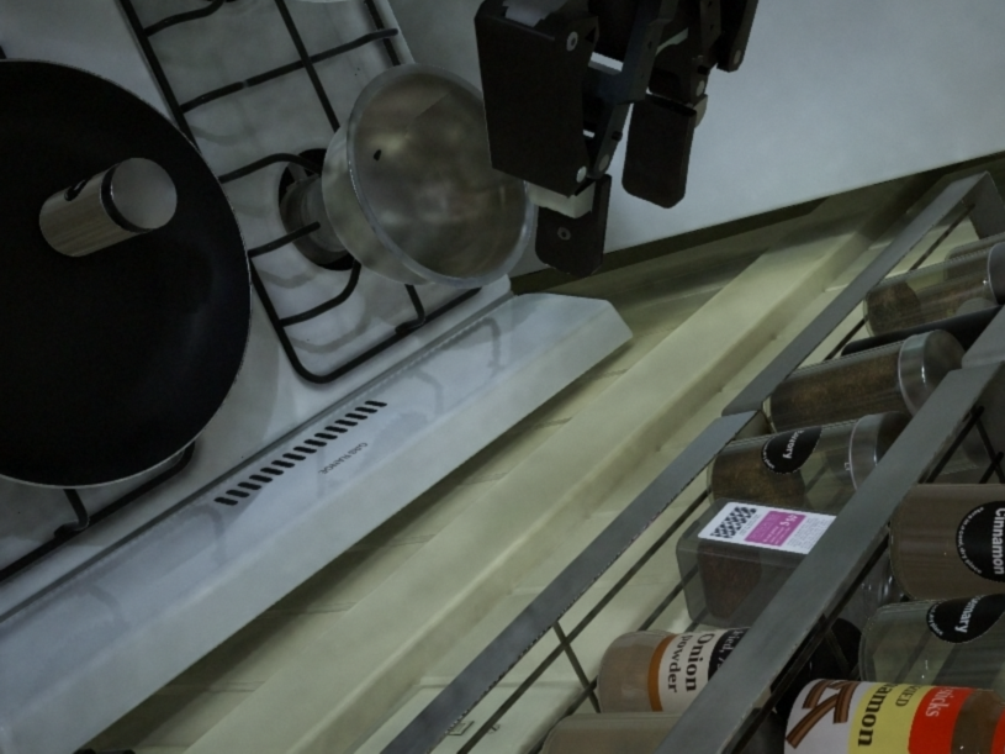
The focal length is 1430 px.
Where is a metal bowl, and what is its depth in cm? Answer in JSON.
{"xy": [419, 240], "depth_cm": 115.6}
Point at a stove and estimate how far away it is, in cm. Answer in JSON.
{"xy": [175, 110], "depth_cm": 103.9}
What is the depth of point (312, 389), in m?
1.095
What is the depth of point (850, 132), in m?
1.088
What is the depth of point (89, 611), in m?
0.876
